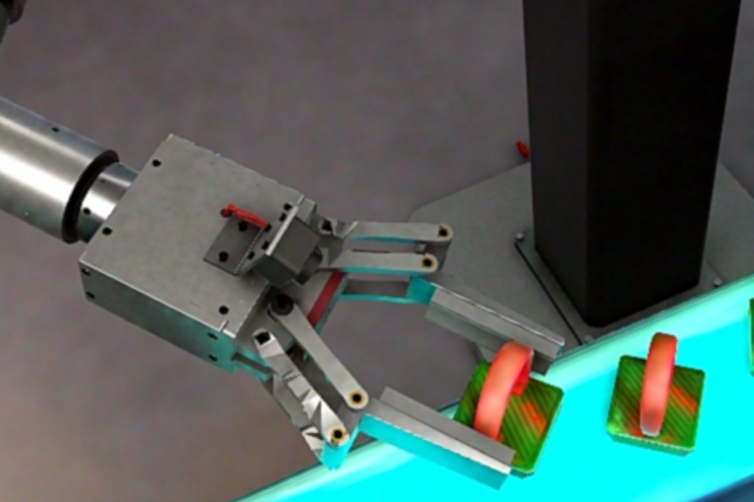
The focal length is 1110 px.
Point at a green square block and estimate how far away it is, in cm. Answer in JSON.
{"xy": [520, 417], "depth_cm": 50.2}
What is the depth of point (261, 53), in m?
1.886
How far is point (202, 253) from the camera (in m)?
0.504
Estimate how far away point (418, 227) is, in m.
0.522
